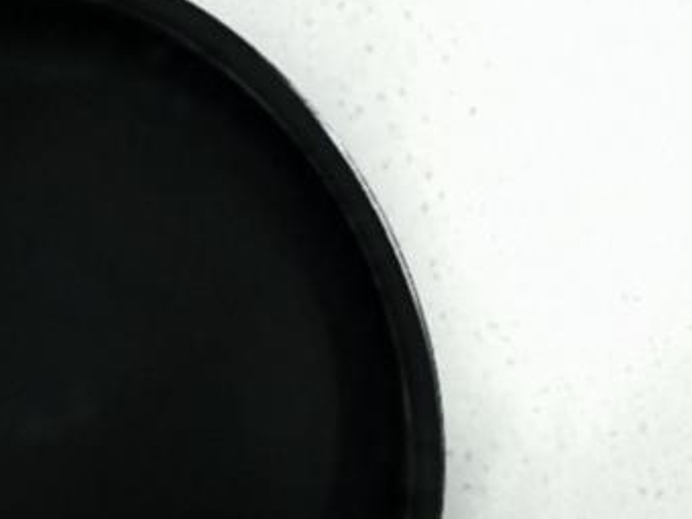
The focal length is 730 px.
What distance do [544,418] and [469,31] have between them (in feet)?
0.424

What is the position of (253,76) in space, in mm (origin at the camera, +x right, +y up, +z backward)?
(-22, 44, -171)

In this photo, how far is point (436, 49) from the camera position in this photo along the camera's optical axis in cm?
22.6

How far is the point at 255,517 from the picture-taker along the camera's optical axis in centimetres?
24.0

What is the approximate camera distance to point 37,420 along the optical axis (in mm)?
242

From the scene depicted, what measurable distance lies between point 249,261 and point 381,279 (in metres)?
0.070

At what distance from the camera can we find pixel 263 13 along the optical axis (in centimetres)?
22.9

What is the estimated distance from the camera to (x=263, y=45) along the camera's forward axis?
23.0 centimetres

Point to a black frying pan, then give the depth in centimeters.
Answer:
(74,393), 24.0 centimeters

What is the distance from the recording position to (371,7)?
227 mm

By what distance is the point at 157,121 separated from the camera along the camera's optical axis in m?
0.230

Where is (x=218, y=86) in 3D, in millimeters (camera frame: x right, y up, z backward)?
(-39, 53, -219)

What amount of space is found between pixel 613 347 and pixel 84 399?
18.0 centimetres

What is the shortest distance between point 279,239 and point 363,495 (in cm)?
8.8

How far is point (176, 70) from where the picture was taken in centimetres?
22.2
